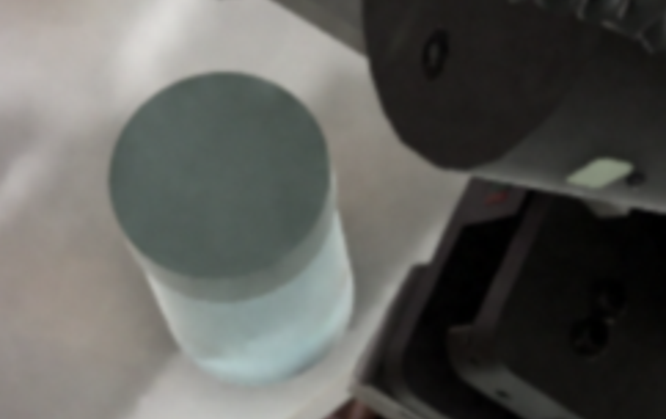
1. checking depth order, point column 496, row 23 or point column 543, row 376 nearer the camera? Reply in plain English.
From the camera's viewpoint, the closer of point column 496, row 23 and point column 543, row 376 is point column 496, row 23.
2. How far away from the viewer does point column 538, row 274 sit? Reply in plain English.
Seen from the camera, point column 538, row 274 lies at a depth of 0.335 m.
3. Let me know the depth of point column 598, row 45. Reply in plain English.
From the viewpoint of this photo, point column 598, row 45 is 0.222 m away.
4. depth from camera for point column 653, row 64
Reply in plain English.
The scene depth at point column 653, row 64 is 0.225 m.
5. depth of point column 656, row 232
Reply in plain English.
The scene depth at point column 656, row 232 is 0.343 m.
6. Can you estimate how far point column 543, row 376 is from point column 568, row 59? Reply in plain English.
Measured point to point, point column 568, row 59 and point column 543, row 376 are 0.114 m apart.
